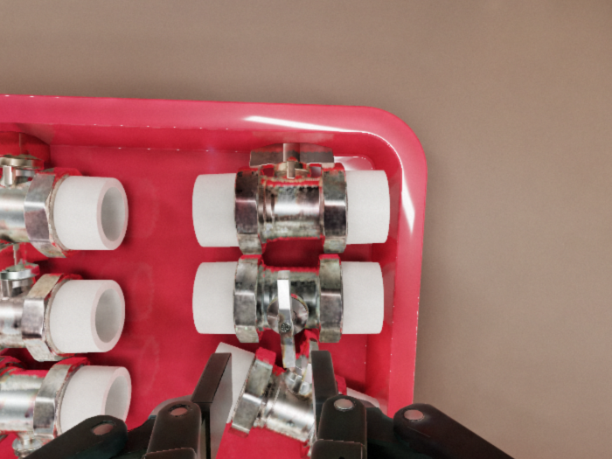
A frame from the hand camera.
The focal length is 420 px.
Prompt: depth from camera for the spot at x=3, y=38
(Unit: cm) Digits only.
Response: 25.1

Prompt: Which has the lower depth value, the spot at x=68, y=52 or the pipe fitting at x=323, y=306?
Response: pipe fitting at x=323, y=306

Prompt: How far back from the lens is the spot at x=392, y=330? (Unit: cm) Digits only.
Response: 24.1

Prompt: For this image, determine the depth of the spot at x=272, y=413. (Unit: cm) Digits only.
Response: 23.2

Prompt: depth from camera for the spot at x=562, y=66
(Unit: cm) Digits only.
Response: 25.3

Prompt: I want to know how far the spot at x=392, y=330 is from the pipe fitting at x=323, y=306. (Unit: cm) Digits only.
Response: 5.0

Prompt: How far away does the spot at x=4, y=417 sit from the point where this was shot? (Unit: cm) Digits only.
Response: 23.2

